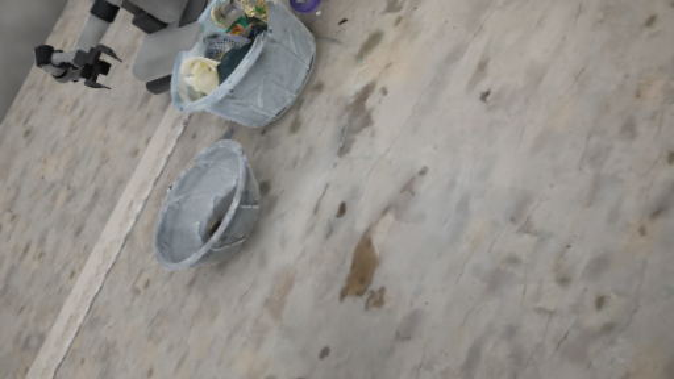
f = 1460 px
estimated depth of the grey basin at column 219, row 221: 4.6 m
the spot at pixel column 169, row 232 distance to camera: 4.7 m
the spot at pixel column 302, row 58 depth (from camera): 4.6 m
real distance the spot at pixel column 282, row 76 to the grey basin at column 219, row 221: 0.5 m
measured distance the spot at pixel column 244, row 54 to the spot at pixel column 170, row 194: 0.5 m
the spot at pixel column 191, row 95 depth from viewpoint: 4.8 m
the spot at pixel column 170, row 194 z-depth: 4.7 m
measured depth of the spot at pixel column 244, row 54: 4.5 m
